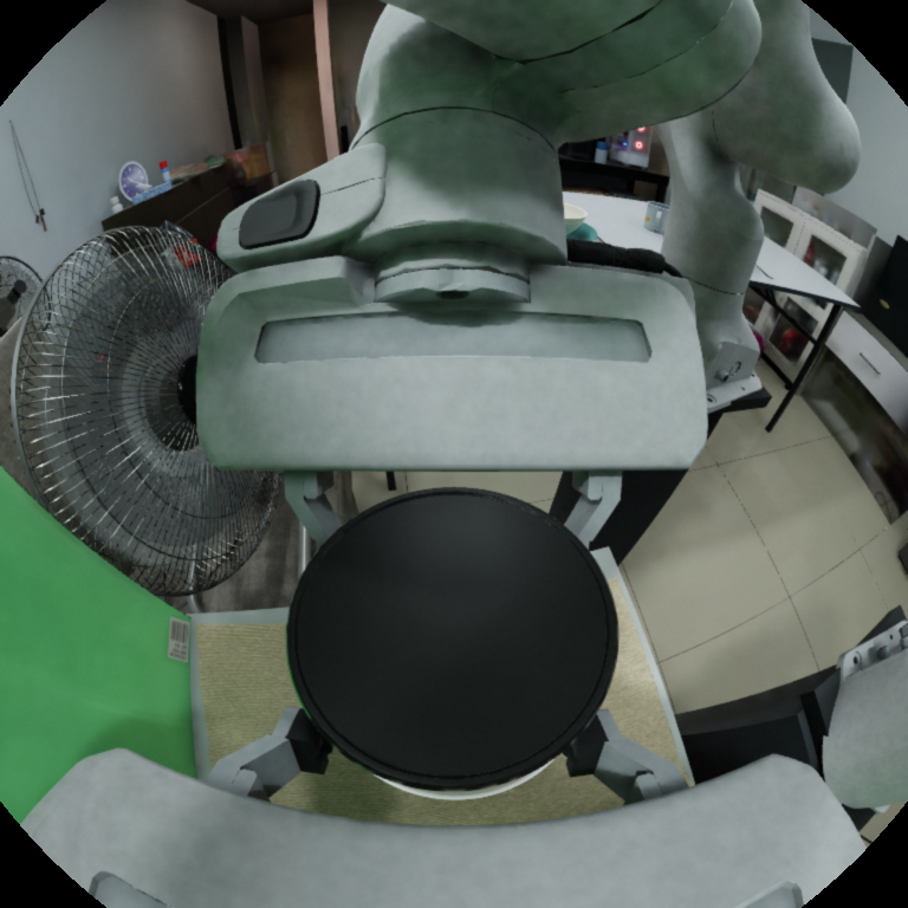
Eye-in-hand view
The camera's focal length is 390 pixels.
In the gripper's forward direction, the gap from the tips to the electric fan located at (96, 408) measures 20.3 cm.
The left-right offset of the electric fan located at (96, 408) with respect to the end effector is 38.1 cm to the left.
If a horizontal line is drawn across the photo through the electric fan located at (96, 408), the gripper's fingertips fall below it.
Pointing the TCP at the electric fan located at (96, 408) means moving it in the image up.
